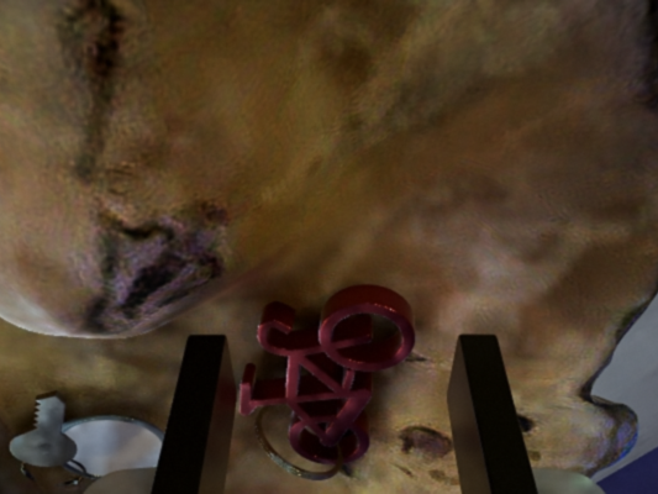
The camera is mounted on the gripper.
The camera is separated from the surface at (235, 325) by 135 mm.
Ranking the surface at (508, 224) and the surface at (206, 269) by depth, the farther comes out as the surface at (508, 224).
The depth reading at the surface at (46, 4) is 59 mm.
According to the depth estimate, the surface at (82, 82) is 64 mm from the camera.
